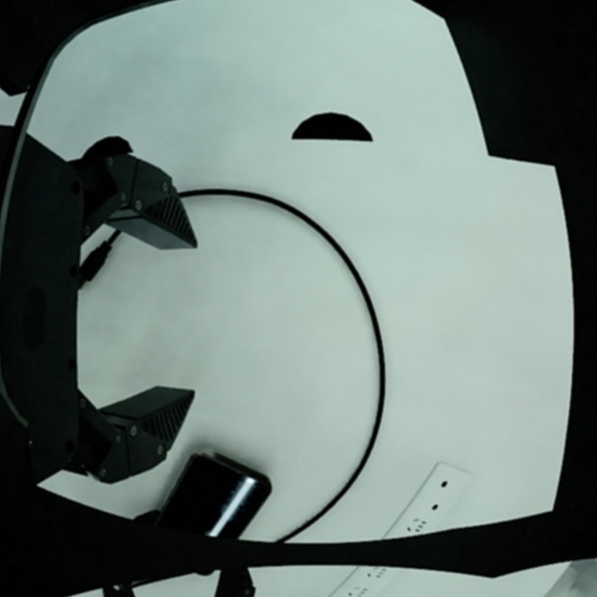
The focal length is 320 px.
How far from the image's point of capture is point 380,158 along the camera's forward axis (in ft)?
0.974

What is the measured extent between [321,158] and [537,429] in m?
0.438

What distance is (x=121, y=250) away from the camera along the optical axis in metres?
0.261

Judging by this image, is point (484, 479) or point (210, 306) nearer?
point (210, 306)

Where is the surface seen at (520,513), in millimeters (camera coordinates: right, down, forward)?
(333, 328, 330)

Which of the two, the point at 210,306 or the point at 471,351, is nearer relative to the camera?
the point at 210,306

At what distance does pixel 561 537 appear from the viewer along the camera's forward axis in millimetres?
9

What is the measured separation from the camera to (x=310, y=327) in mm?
286

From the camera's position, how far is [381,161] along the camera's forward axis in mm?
297

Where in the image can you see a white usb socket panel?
(426,511)

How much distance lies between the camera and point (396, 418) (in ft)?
0.976

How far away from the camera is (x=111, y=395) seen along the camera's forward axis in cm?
25.9

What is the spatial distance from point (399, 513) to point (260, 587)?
0.190 metres

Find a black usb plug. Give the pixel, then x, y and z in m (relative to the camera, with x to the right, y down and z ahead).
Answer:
[98,257], at (-0.180, -0.035, 0.250)

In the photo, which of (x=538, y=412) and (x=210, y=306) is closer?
(x=210, y=306)

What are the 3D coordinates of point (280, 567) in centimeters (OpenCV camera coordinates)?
(-2.1, 30.8, 27.9)

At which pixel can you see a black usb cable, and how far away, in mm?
(316, 226), 281 mm

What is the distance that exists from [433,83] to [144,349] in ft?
1.423

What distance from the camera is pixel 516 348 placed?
1.054 ft

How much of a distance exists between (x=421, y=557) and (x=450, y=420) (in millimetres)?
356
